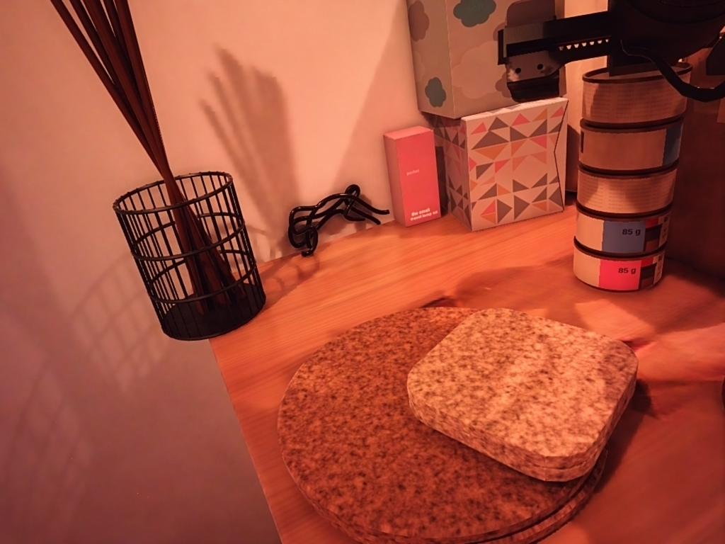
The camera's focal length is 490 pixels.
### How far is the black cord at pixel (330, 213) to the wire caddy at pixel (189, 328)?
20.9cm

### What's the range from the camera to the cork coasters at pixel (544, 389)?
24.8cm

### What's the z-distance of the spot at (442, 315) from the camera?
36.8cm

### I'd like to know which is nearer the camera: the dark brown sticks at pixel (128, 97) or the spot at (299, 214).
the dark brown sticks at pixel (128, 97)

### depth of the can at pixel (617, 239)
37.2cm

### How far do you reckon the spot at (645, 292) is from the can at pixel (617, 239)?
5.5cm

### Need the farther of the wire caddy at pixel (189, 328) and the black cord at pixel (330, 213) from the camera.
the black cord

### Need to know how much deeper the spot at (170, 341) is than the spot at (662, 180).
19.4cm

